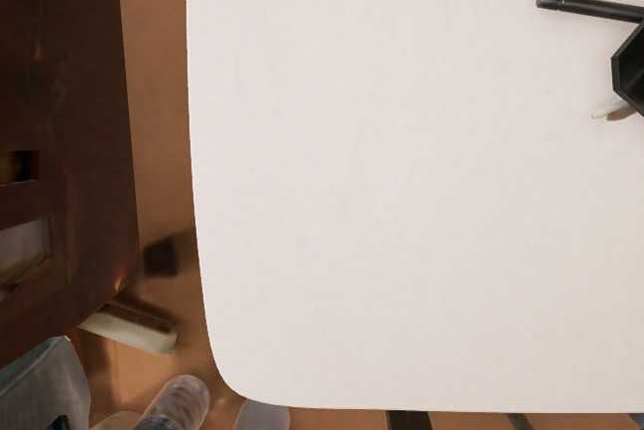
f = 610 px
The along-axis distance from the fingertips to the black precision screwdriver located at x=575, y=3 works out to 11.9 inches.
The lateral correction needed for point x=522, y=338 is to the right.
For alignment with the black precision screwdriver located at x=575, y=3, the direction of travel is right.
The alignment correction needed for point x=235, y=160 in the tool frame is 2.6 inches to the left and 4.4 inches down.
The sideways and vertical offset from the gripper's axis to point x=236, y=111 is 2.6 inches to the left and 3.4 inches down.
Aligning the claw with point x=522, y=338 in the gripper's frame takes 4.6 inches to the right and 8.2 inches down.
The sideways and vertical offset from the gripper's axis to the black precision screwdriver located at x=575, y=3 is 5.5 inches to the right and 0.8 inches down.
